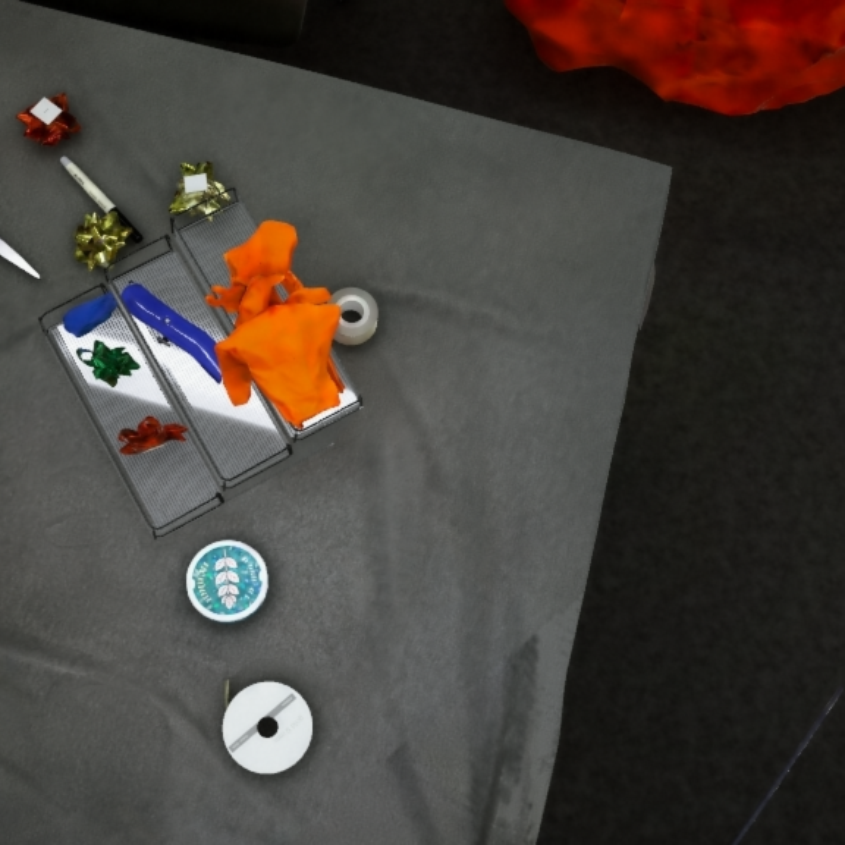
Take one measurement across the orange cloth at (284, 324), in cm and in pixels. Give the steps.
Real size ≈ 10.1 cm
Edges: (231, 334), (340, 315)
Size in pixels = sqrt((340 - 231)^2 + (334 - 315)^2) = 111 px
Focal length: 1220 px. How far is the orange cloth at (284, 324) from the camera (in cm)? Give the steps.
Depth = focal length * real size / size in pixels = 1220 * 10.1 / 111 = 111.0 cm
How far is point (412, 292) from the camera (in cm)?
128.4
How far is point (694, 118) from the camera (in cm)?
220.3
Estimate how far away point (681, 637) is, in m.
1.910
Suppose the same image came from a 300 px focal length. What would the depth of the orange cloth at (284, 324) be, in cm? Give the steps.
Depth = focal length * real size / size in pixels = 300 * 10.1 / 111 = 27.3 cm
